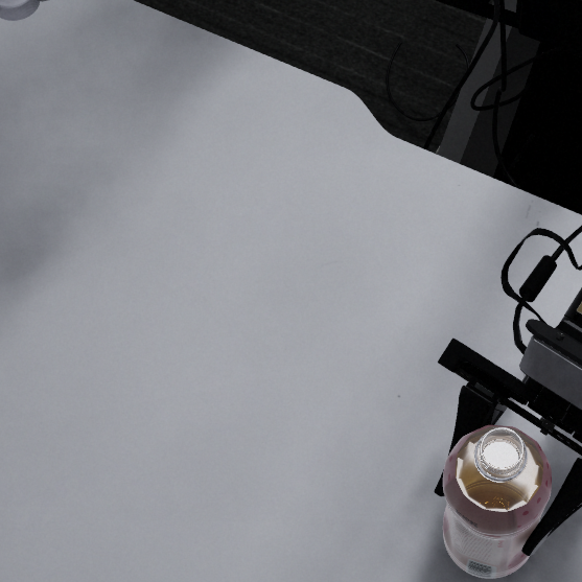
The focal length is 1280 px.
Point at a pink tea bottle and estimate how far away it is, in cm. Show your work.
Position in the image: (511, 463)
Edges: (446, 502), (547, 502)
Apparent span = 547 - 446 = 101 px
True span ≈ 6.0 cm
Distance = focal length · true span / apparent span = 1280 · 6.0 / 101 = 76.0 cm
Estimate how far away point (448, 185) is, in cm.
105.5
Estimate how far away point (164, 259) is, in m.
1.027
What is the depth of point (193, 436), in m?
0.966
